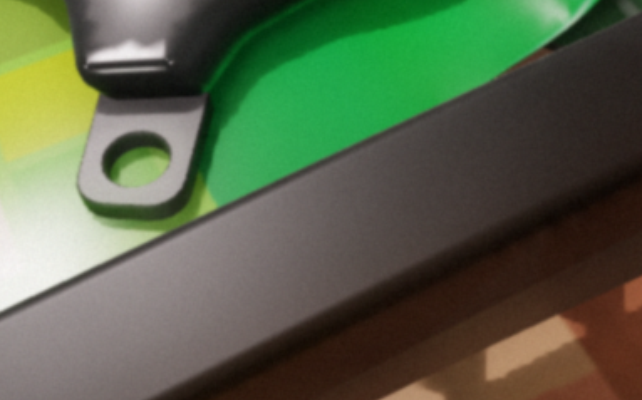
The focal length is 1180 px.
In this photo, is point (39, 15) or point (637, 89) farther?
point (39, 15)

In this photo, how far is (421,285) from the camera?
10.2 centimetres

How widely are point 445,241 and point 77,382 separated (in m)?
0.033

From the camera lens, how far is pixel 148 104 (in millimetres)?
174

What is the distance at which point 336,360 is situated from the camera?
0.344 ft

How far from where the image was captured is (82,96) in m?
0.182

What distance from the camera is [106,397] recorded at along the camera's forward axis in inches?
3.84

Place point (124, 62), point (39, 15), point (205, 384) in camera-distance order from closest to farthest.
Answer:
point (205, 384) < point (124, 62) < point (39, 15)

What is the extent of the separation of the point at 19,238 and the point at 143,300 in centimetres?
7.0

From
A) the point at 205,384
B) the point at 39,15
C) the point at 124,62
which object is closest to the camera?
the point at 205,384

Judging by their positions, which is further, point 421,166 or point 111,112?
point 111,112

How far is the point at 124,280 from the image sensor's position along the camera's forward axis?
0.104 metres

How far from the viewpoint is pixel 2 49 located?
0.620 ft

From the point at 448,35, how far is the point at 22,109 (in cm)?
6.6

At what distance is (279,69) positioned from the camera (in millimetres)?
181

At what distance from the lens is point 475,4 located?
185mm

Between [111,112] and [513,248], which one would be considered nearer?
[513,248]

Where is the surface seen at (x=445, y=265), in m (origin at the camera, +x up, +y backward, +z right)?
(-0.006, -0.102, 0.011)

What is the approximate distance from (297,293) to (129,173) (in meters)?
0.076

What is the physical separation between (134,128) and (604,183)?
0.280 ft

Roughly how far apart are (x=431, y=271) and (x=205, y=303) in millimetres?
20

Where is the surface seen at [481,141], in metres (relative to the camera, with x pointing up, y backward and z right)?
(0.005, -0.109, 0.015)

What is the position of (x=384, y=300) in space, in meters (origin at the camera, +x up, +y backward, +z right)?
(-0.009, -0.101, 0.005)
